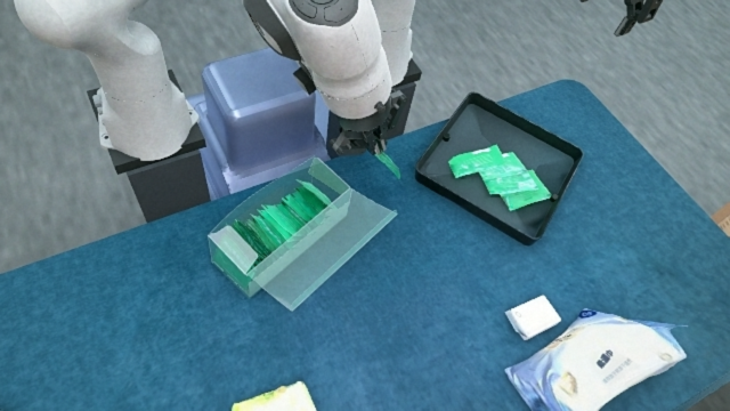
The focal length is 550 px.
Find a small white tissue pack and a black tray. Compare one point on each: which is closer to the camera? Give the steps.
Small white tissue pack: pixel (524, 324), depth ≈ 93.3 cm
Black tray: pixel (549, 152), depth ≈ 117.2 cm
Comparison: 93.3 < 117.2
Closer: small white tissue pack
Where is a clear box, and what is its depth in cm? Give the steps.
Location: (343, 219)
Opposite edges: (235, 286), (346, 183)
Size in pixels = √((346 - 235)² + (286 - 183)²) = 151 px
Real size ≈ 25.8 cm
Depth = focal length × real size / size in pixels = 550 × 25.8 / 151 = 94.0 cm
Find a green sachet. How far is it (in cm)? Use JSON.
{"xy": [511, 200], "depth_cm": 108.5}
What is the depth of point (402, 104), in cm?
76.6
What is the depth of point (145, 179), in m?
1.061
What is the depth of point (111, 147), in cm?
102.5
